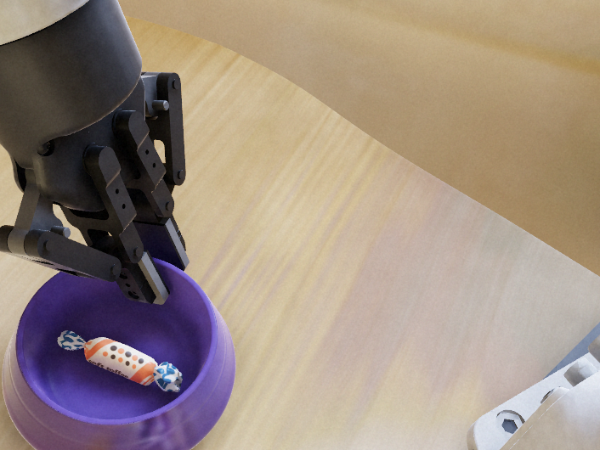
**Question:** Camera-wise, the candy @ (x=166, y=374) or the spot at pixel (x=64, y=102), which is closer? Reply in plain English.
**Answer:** For the candy @ (x=166, y=374) versus the spot at pixel (x=64, y=102), closer to the camera is the spot at pixel (x=64, y=102).

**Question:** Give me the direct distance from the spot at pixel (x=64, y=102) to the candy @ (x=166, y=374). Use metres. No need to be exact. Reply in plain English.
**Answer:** Going straight from the spot at pixel (x=64, y=102) to the candy @ (x=166, y=374) covers 0.15 m.

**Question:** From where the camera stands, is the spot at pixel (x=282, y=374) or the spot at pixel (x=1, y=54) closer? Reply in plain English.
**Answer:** Of the spot at pixel (x=1, y=54) and the spot at pixel (x=282, y=374), the one nearer the lens is the spot at pixel (x=1, y=54).

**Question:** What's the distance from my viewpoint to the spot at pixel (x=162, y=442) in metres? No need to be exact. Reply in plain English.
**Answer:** The spot at pixel (x=162, y=442) is at a depth of 0.37 m.

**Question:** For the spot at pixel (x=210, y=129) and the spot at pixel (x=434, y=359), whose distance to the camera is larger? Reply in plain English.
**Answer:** Comparing how far the spot at pixel (x=210, y=129) and the spot at pixel (x=434, y=359) are from the camera, the farther is the spot at pixel (x=210, y=129).

